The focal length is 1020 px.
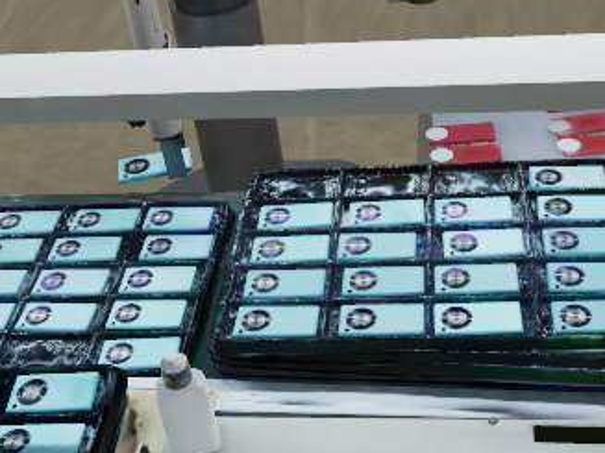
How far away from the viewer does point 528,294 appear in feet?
4.164

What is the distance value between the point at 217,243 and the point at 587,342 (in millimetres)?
576

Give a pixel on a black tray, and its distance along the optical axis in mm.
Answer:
(197, 311), 1420 mm

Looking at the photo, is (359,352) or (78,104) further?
(359,352)

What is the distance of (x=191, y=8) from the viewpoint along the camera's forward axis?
1745mm

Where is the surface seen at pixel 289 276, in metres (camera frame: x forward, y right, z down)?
(1.356, -0.017, 0.066)

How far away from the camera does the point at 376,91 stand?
902 millimetres

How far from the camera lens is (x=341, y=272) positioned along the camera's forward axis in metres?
1.360

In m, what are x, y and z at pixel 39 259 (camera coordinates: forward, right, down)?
(1.553, -0.394, 0.050)

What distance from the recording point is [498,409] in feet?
4.018

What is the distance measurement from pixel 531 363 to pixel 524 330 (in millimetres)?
44

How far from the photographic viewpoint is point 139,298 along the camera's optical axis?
146.0cm

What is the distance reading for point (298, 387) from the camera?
129.2 centimetres

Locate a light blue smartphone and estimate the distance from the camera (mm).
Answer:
(152, 163), 1481 mm

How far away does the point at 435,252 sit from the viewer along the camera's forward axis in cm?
136.9

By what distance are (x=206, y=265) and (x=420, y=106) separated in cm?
66.1

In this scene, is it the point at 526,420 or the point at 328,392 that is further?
the point at 328,392

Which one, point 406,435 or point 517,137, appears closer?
point 406,435

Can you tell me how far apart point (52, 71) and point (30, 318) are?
1.827ft
